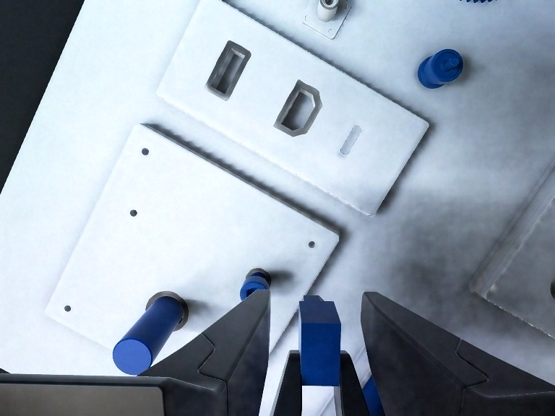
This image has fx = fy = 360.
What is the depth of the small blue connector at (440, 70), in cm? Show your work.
True span ≈ 1.3 cm
Edges: (433, 55), (447, 82)
Span in the image = √((447 − 433)² + (82 − 55)²) = 30 px
Depth = focal length × true span ÷ span in the image = 360 × 1.3 ÷ 30 = 15.6 cm
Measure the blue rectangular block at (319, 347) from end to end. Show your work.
True span ≈ 3.1 cm
Edges: (319, 296), (319, 386)
Span in the image = 386 − 296 = 90 px
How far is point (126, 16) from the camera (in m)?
0.168
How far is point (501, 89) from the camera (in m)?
0.169
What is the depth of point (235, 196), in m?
0.171
